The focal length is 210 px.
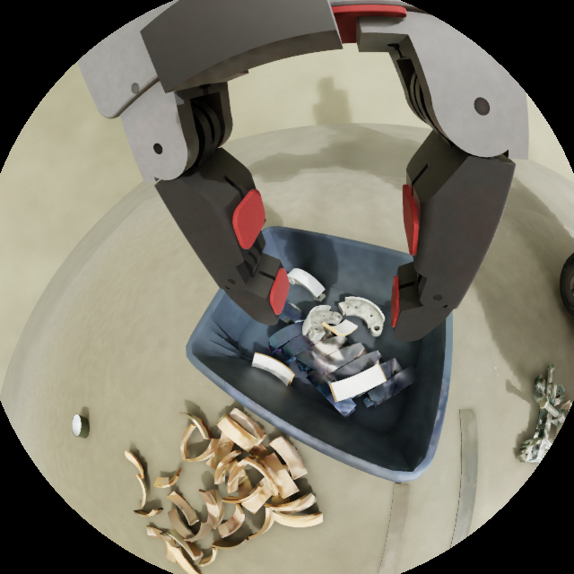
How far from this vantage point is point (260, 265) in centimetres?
16.3

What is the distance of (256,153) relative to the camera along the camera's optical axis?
3.508ft

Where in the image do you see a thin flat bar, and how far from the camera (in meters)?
(401, 490), 0.149 meters

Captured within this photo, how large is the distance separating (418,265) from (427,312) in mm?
46

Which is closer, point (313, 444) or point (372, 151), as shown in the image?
point (313, 444)

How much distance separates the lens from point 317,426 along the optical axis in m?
0.18

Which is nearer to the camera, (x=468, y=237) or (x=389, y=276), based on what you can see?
(x=468, y=237)

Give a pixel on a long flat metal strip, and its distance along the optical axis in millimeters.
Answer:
(471, 428), 164 millimeters

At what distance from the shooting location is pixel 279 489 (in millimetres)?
173

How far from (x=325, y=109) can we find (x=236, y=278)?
178.8cm

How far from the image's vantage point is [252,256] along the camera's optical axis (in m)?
0.15

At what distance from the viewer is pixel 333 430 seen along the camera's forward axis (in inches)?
6.94

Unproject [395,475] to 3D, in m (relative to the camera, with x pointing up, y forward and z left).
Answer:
(-0.159, 0.112, -0.091)

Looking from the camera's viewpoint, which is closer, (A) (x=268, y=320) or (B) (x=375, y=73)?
(A) (x=268, y=320)

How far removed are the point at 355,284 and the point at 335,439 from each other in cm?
23.2

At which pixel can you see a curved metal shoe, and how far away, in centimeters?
(360, 303), 31.5 centimeters

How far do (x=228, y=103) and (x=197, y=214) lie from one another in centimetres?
6.3

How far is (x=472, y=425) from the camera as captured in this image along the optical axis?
0.17 m

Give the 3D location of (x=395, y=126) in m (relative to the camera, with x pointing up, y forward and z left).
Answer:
(1.130, 1.060, -0.769)

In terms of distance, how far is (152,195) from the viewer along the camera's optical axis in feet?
3.89
